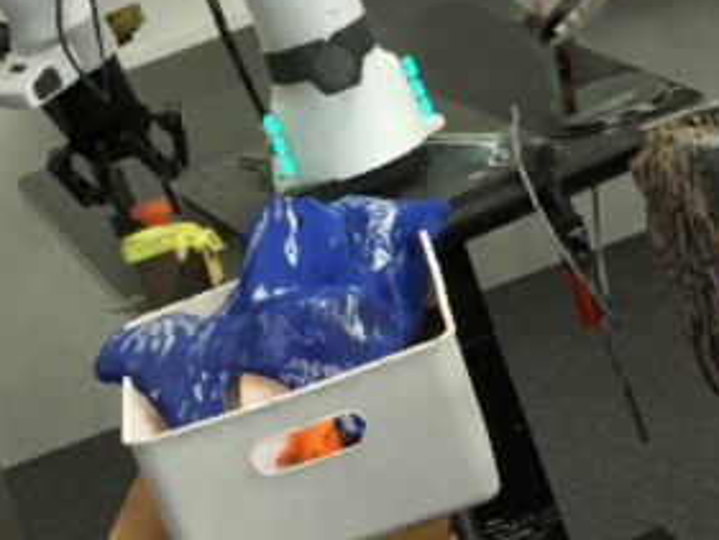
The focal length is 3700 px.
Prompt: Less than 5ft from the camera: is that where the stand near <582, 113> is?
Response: No

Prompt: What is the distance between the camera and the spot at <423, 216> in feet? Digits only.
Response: 11.1

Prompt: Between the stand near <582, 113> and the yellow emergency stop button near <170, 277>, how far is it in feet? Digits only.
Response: 1.7

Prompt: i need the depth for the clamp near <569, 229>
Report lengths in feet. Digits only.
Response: 11.7

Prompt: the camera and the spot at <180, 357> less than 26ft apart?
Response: Yes

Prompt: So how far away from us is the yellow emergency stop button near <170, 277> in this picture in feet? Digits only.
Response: 11.5

